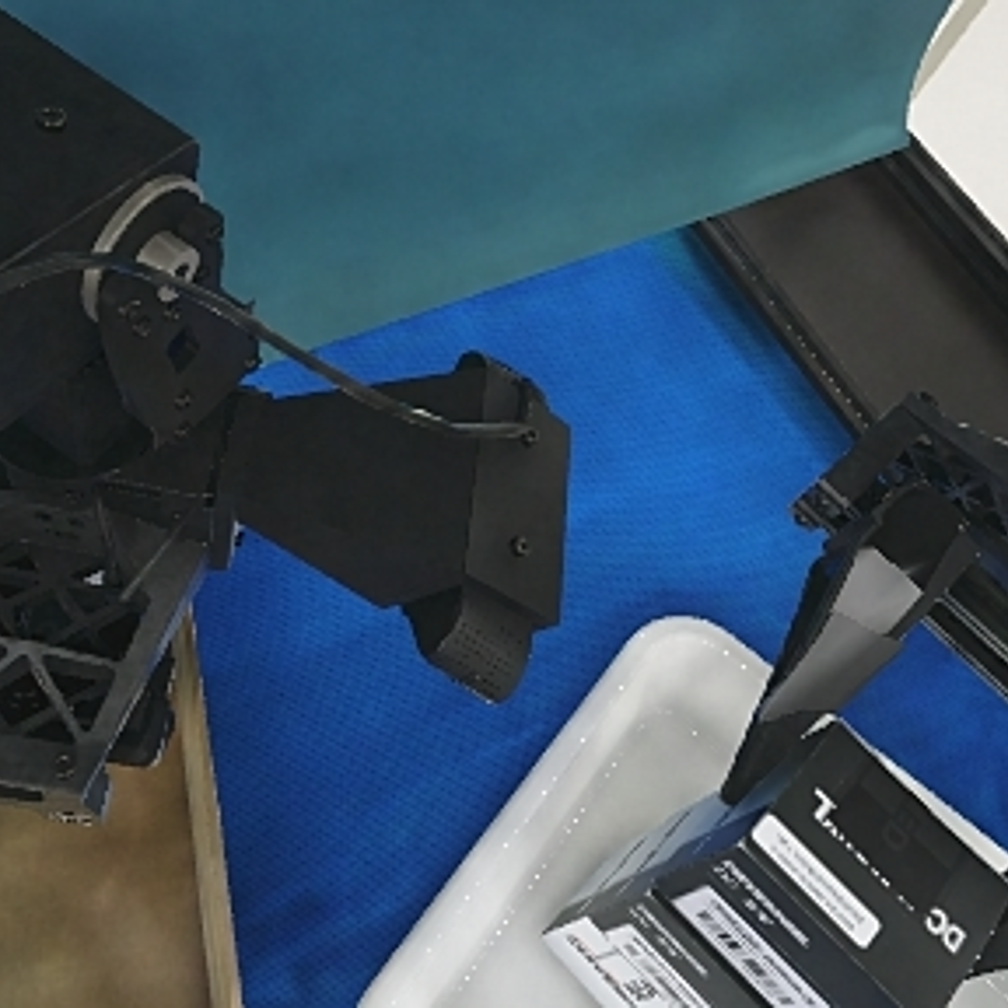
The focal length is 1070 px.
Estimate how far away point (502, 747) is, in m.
0.432
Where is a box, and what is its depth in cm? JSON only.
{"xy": [827, 890], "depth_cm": 25.3}
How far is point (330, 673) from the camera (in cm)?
43.1
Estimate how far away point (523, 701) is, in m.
0.443
